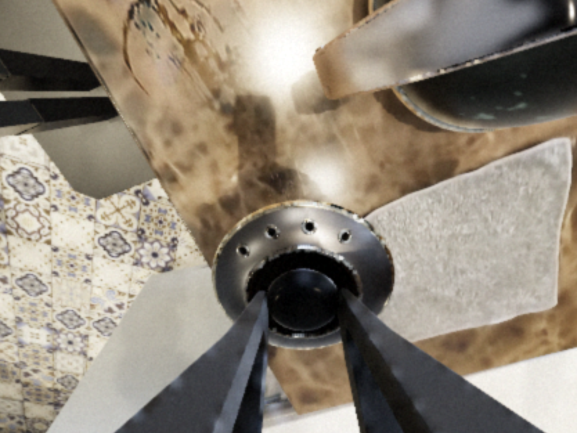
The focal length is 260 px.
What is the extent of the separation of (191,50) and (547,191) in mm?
302

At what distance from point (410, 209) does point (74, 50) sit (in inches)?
41.55

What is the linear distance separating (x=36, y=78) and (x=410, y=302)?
83.8 centimetres

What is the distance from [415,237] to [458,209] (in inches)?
1.63

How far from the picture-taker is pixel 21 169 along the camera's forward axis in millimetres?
1139

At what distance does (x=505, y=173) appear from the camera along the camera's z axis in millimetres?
223

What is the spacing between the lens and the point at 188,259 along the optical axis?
1.391 m

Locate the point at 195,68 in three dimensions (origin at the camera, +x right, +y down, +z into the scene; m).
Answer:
(-0.064, -0.102, 0.179)

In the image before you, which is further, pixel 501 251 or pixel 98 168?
pixel 98 168

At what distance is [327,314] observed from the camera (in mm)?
105

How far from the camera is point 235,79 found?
0.602ft

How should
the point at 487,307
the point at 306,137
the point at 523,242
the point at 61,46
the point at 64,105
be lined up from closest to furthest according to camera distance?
the point at 306,137
the point at 523,242
the point at 487,307
the point at 64,105
the point at 61,46

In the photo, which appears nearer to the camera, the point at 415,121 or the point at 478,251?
the point at 415,121

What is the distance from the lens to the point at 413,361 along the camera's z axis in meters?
0.058

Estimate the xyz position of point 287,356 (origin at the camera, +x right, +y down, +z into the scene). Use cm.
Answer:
(-0.3, 16.2, 30.6)

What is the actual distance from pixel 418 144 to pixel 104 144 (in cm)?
103.0

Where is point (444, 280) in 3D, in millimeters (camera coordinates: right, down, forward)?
(153, 63, 267)

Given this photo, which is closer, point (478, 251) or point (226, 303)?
point (226, 303)

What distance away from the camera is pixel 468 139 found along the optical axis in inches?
8.35

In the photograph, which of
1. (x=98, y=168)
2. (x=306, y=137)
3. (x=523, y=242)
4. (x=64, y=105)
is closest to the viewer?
(x=306, y=137)

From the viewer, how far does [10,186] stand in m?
1.166

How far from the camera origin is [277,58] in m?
0.180

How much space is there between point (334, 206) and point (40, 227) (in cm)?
170.8
